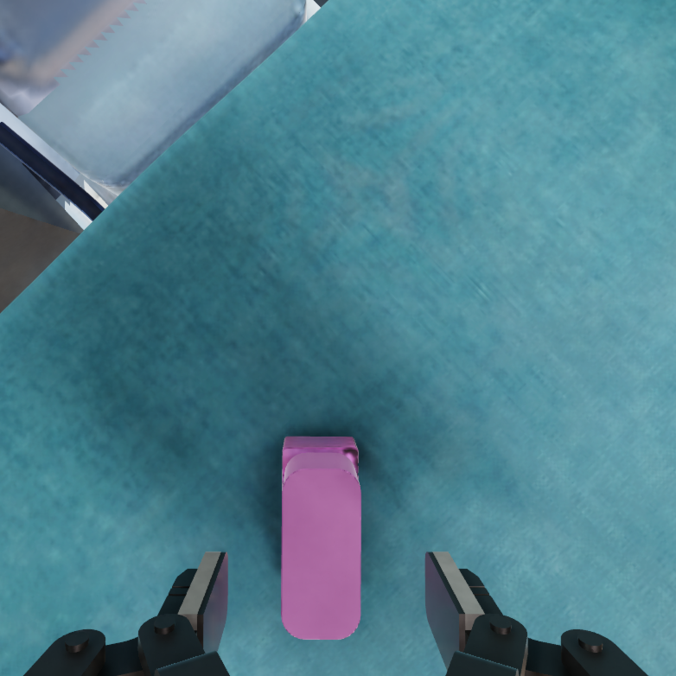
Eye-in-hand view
What distance is the purple block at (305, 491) from the robot's fingertips? Answer in mm. Number only. Answer: 29
Is the point at (622, 315) higher or lower than the gripper's aim point in the wrist camera, and by what distance? Answer in mm. Number only. Positive means up. Answer: +85
Fingertips to the point at (308, 624), what's the distance? Answer in mm. Number only. Answer: 28
Camera view: the point at (622, 315) left or right of the gripper? Answer: right
If the gripper moves 110 mm in the direction it points, is it still short of the point at (622, 315), or not? Answer: No
